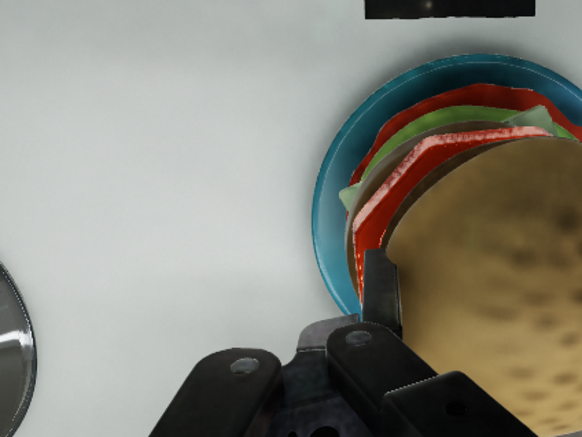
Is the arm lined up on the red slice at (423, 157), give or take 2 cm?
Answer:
no
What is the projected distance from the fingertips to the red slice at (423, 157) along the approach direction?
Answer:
0.7 cm or so.
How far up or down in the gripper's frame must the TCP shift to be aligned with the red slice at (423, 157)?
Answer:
The gripper should go 2.5 cm up.
